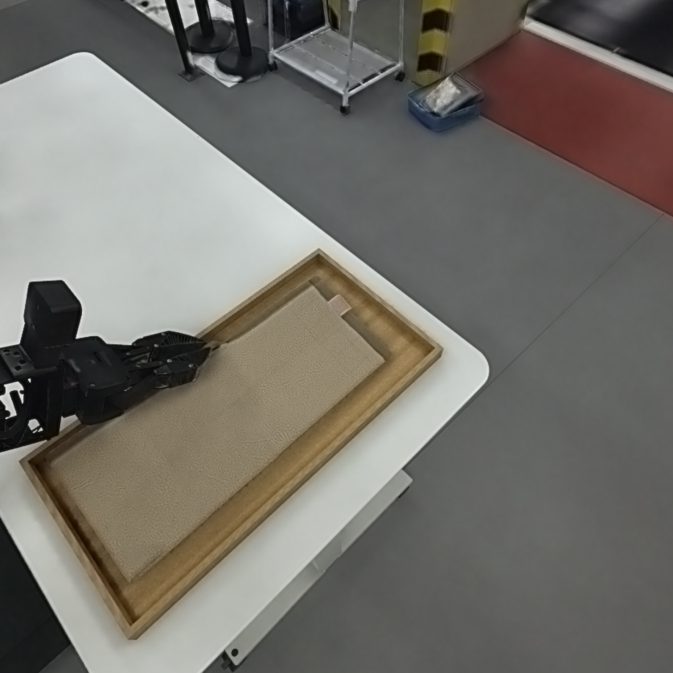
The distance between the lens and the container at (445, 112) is 7.4 feet.
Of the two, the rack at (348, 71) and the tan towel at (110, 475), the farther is the rack.
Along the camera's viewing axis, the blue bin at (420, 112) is 7.4 feet out.
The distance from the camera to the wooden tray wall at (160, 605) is 1.8 feet.
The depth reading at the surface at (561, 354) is 5.3 feet.
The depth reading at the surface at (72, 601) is 1.9 feet.
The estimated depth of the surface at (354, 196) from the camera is 6.7 feet.
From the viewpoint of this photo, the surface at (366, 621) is 4.0 feet away.
